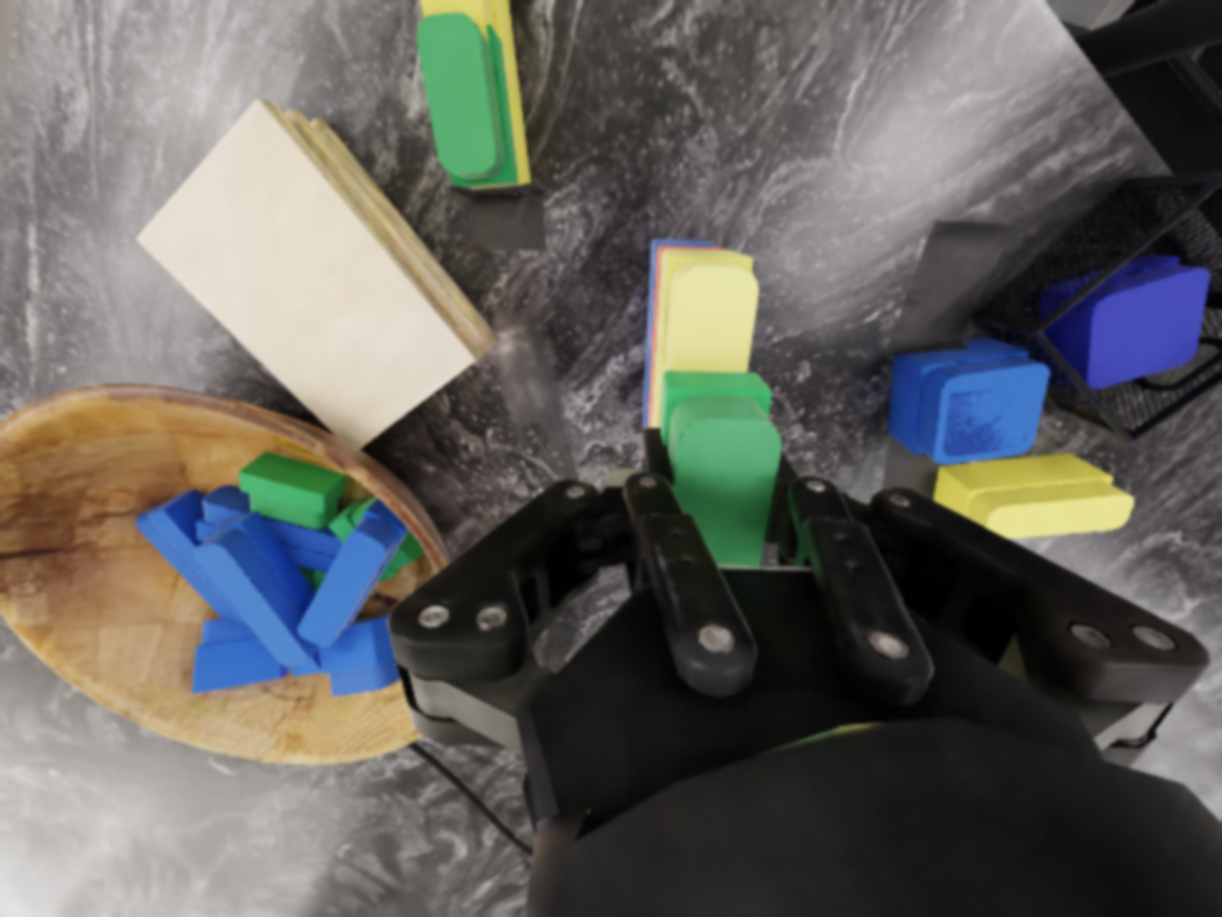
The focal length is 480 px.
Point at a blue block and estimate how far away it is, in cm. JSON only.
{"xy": [970, 421], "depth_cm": 30.0}
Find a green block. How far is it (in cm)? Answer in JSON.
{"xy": [468, 113], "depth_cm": 22.2}
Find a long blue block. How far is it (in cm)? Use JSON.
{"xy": [323, 623], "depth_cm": 37.1}
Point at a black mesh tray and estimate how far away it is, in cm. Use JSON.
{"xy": [1171, 247], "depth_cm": 30.2}
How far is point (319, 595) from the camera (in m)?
0.359
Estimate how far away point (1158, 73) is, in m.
1.024
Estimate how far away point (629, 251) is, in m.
0.317
